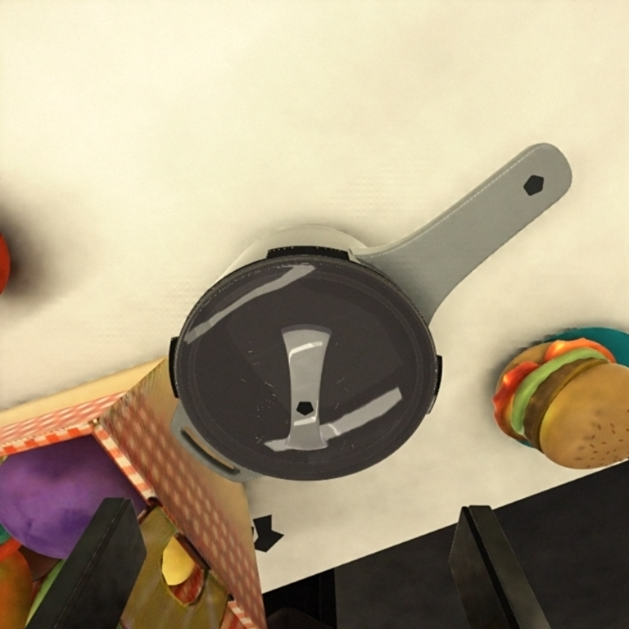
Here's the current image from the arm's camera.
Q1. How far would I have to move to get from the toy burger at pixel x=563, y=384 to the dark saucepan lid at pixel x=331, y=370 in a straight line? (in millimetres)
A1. Approximately 144 mm

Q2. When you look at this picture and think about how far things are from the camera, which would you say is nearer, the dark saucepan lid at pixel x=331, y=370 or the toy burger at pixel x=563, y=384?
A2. The dark saucepan lid

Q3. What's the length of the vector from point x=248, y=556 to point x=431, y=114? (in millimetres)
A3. Approximately 291 mm

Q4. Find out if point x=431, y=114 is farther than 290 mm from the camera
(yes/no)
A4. No

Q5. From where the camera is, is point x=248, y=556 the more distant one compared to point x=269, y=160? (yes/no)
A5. Yes

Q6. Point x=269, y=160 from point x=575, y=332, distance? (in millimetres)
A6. Approximately 217 mm

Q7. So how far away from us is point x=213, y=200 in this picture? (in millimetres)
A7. Approximately 210 mm

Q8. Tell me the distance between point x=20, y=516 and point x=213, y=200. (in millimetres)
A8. Approximately 177 mm

